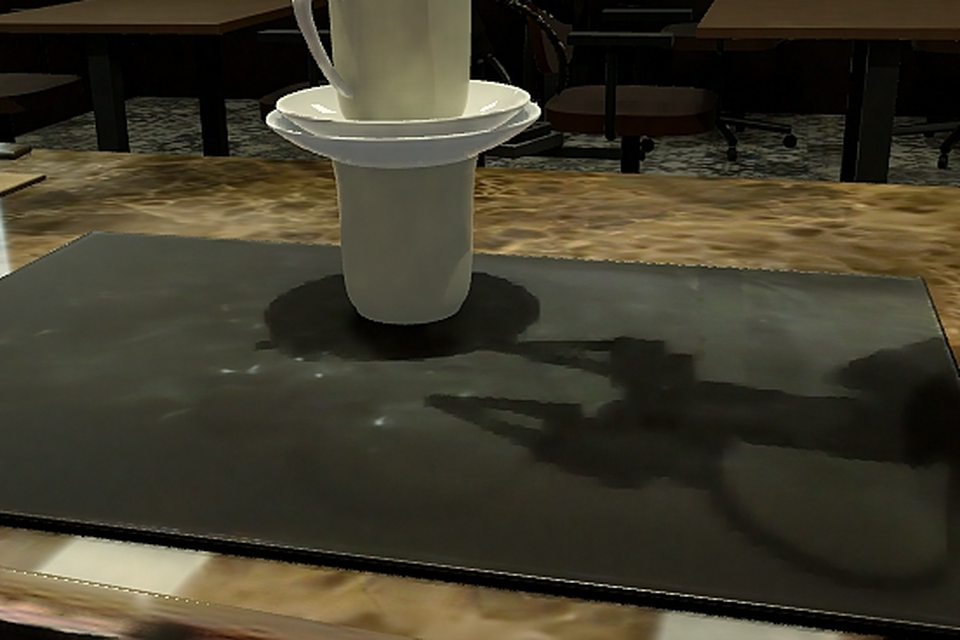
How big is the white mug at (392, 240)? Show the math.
Real size ≈ 7.8 cm
Endpoints: (341, 242), (472, 239)
Size in pixels = sqrt((472 - 341)^2 + (242 - 239)^2) = 131 px
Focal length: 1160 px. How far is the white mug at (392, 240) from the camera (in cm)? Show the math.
Distance from the camera = focal length * real size / size in pixels = 1160 * 7.8 / 131 = 69.1 cm
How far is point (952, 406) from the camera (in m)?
0.559
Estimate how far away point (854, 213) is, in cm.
90.9
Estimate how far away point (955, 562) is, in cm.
43.2
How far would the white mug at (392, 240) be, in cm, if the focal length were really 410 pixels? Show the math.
Distance from the camera = focal length * real size / size in pixels = 410 * 7.8 / 131 = 24.4 cm
